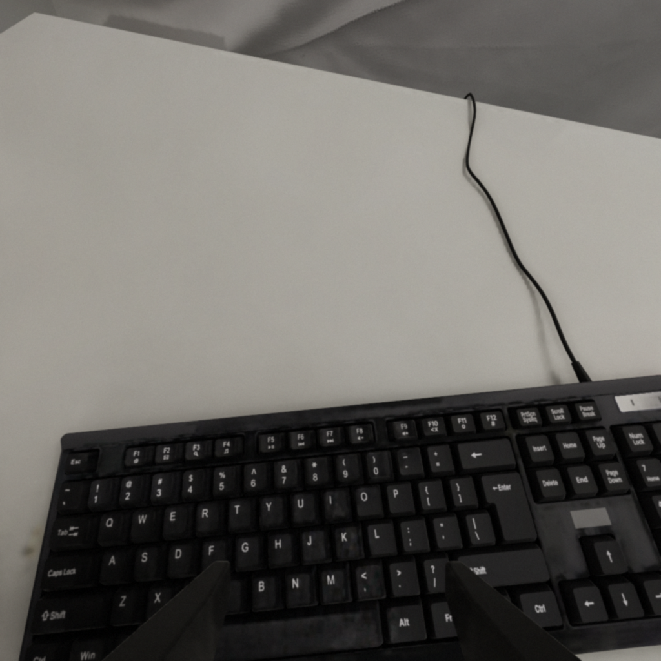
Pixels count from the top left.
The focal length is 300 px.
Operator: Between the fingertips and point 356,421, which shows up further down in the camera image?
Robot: The fingertips.
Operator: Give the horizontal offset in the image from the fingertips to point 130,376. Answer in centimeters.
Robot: 16.3 to the left
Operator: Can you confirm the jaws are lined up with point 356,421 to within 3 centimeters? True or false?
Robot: True.
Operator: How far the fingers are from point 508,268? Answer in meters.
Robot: 0.273
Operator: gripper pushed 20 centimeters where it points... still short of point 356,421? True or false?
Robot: False.
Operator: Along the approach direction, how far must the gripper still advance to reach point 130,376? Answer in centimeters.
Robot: 15.6
